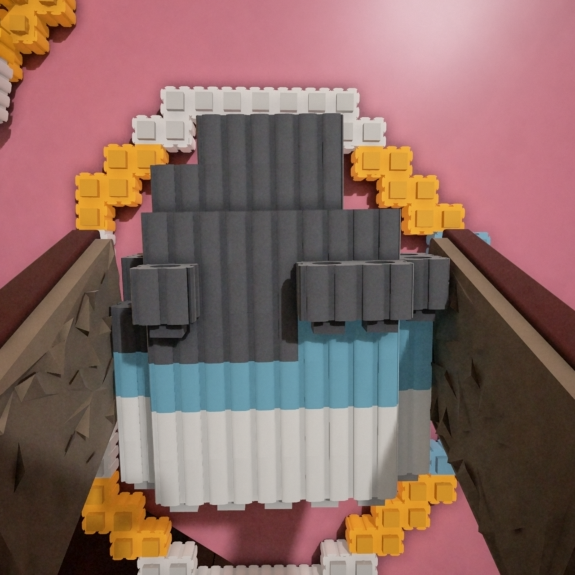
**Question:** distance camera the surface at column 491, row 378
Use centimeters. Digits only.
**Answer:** 4.9

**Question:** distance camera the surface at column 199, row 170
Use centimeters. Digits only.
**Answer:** 6.2

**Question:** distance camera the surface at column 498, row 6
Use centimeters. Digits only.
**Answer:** 11.2

